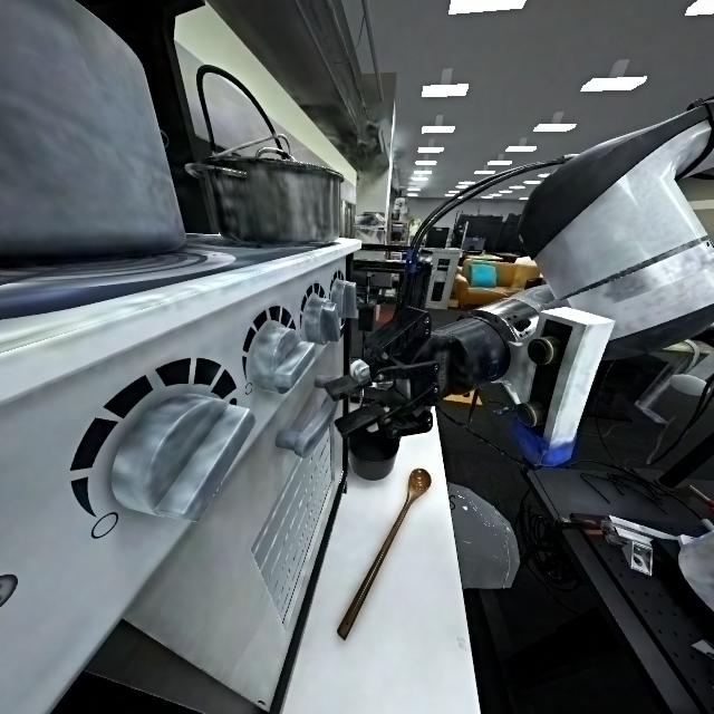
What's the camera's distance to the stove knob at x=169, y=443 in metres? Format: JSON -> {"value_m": 0.072}
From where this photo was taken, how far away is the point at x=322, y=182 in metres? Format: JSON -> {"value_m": 0.182}
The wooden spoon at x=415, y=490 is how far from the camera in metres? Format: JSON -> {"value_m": 0.536}
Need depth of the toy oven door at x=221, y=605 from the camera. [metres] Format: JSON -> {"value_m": 0.139}
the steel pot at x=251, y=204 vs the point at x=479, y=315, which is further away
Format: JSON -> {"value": "point at x=479, y=315"}
